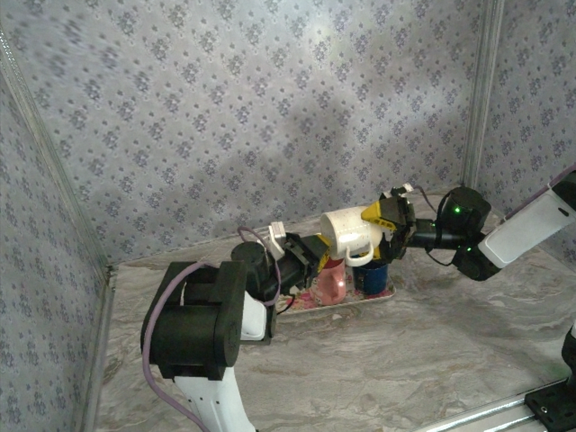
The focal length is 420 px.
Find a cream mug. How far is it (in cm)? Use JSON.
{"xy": [360, 238], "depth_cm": 75.1}
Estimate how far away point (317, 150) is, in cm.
124.5
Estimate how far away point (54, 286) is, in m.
0.910
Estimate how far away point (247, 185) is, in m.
1.242
